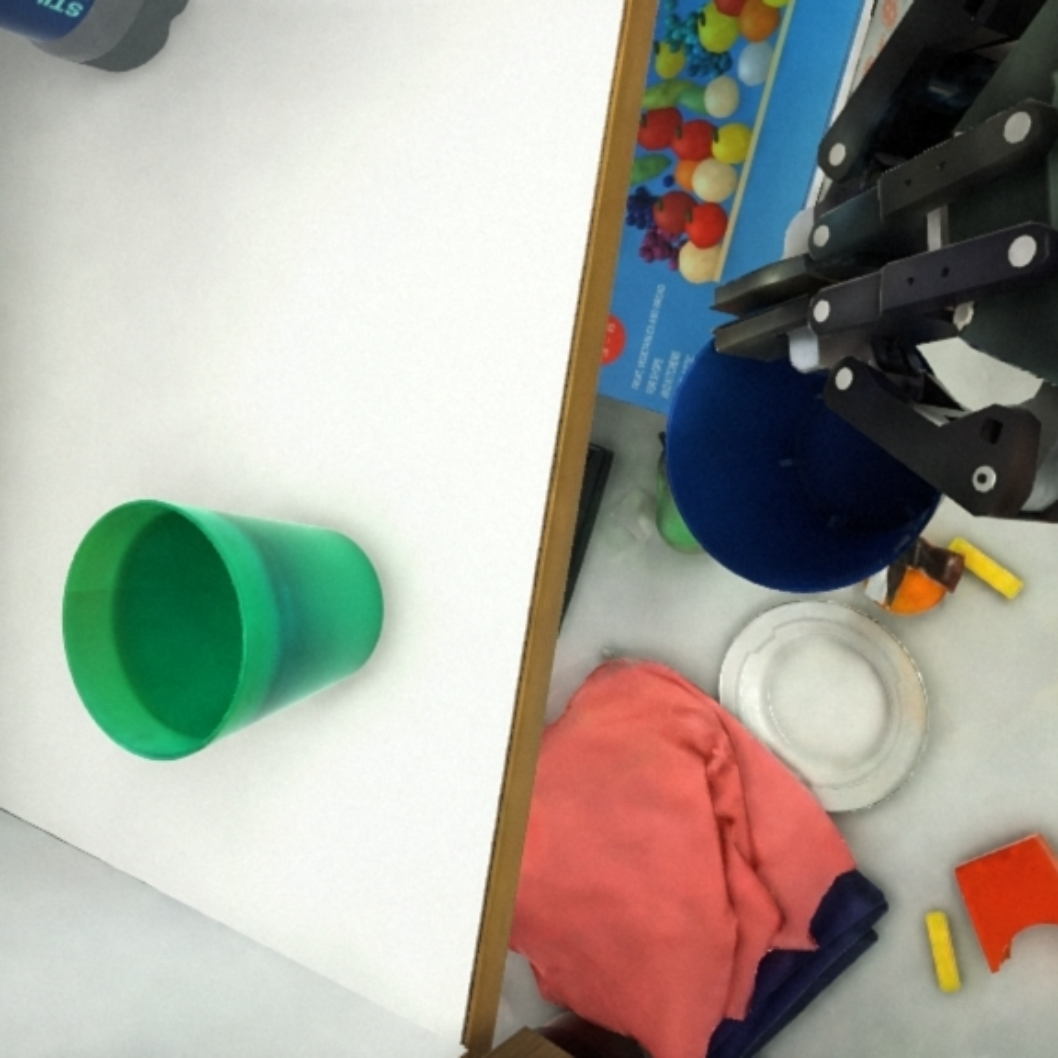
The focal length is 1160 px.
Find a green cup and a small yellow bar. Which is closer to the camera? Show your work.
Green cup: pixel (197, 654), depth ≈ 39.9 cm
Small yellow bar: pixel (989, 572), depth ≈ 77.7 cm
Compare the depths: 39.9 < 77.7
Closer: green cup
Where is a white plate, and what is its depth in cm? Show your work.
Location: (832, 739)
Edge pixels: (753, 617), (910, 774)
Apparent size = sqrt((910 - 753)^2 + (774 - 617)^2) = 222 px
Physical size ≈ 15.3 cm
Depth = focal length * physical size / apparent size = 1160 * 15.3 / 222 = 79.9 cm
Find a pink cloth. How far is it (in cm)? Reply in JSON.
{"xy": [632, 932], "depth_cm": 87.8}
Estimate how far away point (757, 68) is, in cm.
67.6
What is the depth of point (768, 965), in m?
0.865
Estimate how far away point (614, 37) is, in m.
0.348
